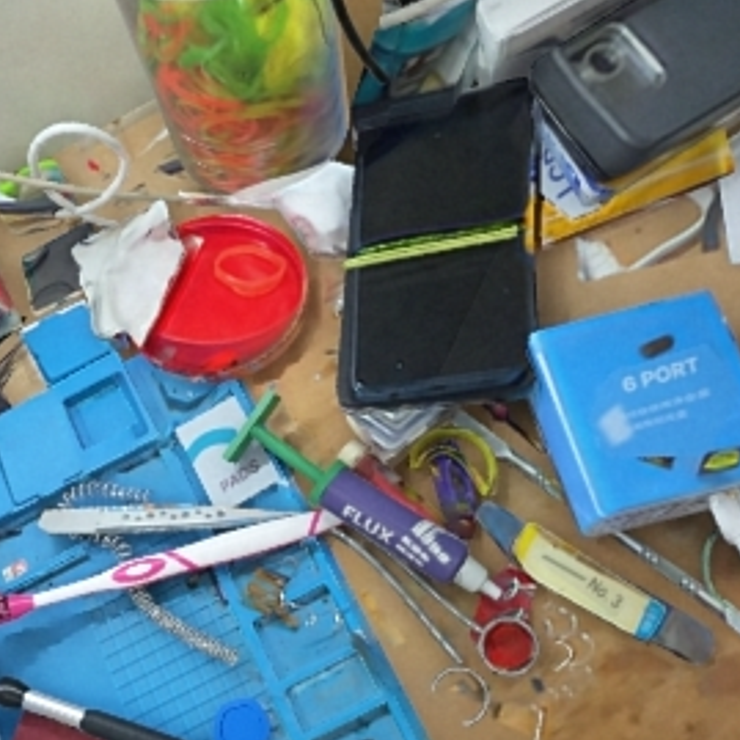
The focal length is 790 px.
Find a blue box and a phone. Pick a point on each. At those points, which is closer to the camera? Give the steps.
Blue box: at (700, 414), depth ≈ 33.6 cm
Phone: at (444, 182), depth ≈ 41.1 cm
Comparison: 33.6 < 41.1
Closer: blue box
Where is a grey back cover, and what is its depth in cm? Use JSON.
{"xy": [683, 34], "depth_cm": 39.6}
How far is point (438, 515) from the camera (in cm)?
37.2
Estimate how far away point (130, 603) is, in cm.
38.8
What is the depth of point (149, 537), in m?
0.397
